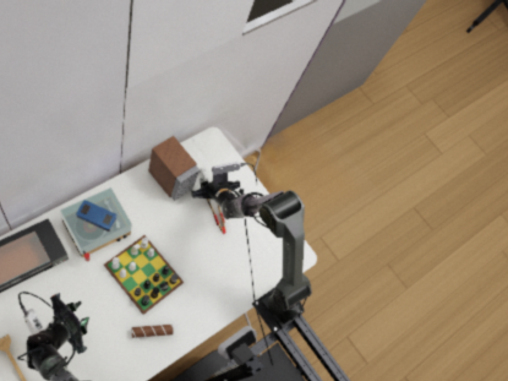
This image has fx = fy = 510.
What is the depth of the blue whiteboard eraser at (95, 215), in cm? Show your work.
Physical span ≈ 11.0 cm
Opposite edges: (79, 208), (113, 223)
Span in pixels = √((113 − 79)² + (223 − 208)²) = 37 px
Depth = focal length × physical span / span in pixels = 510 × 11.0 / 37 = 151.6 cm
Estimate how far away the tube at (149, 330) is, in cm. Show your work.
Physical span ≈ 12.1 cm
Opposite edges: (132, 332), (173, 329)
Span in pixels = √((173 − 132)² + (332 − 329)²) = 41 px
Depth = focal length × physical span / span in pixels = 510 × 12.1 / 41 = 150.5 cm
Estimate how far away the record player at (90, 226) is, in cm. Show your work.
Physical span ≈ 17.7 cm
Opposite edges: (71, 237), (123, 208)
Span in pixels = √((123 − 71)² + (237 − 208)²) = 60 px
Depth = focal length × physical span / span in pixels = 510 × 17.7 / 60 = 150.4 cm
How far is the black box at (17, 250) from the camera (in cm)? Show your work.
Physical span ≈ 13.9 cm
Opposite edges: (10, 235), (31, 277)
Span in pixels = √((31 − 10)² + (277 − 235)²) = 47 px
Depth = focal length × physical span / span in pixels = 510 × 13.9 / 47 = 150.8 cm
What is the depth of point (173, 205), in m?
1.67
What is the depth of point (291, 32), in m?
1.63
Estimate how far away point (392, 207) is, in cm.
268.5
